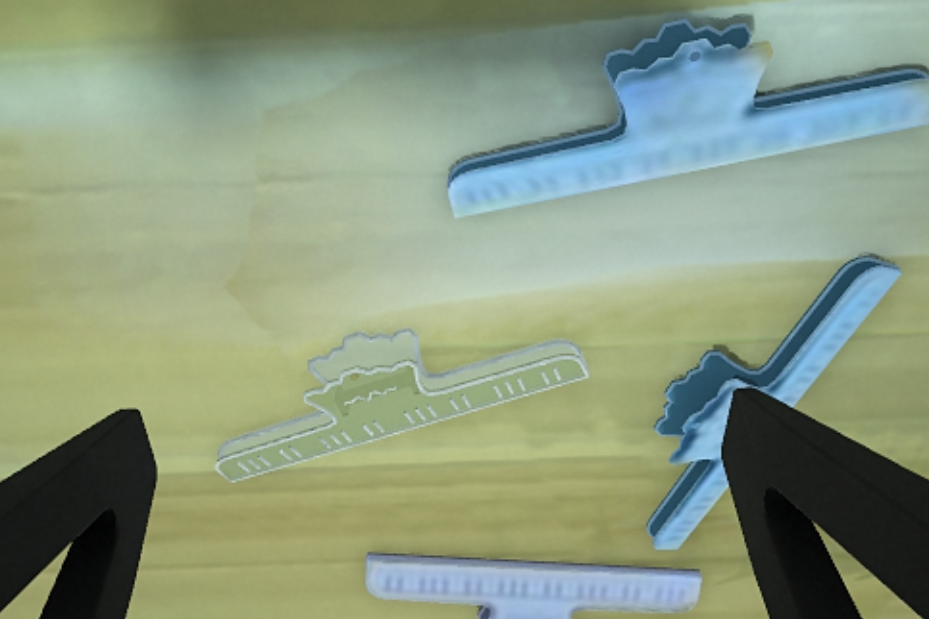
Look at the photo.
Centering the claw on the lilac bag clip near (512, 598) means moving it 0.036m to the right and 0.207m down.
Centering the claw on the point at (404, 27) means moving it 0.007m to the left and 0.032m up.
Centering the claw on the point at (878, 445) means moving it 0.175m to the right and 0.127m down.
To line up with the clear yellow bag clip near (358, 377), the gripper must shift left.
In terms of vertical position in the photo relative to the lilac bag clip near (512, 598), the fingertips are further up.
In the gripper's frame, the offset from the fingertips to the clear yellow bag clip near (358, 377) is 0.024m to the left, 0.078m down and 0.109m forward.
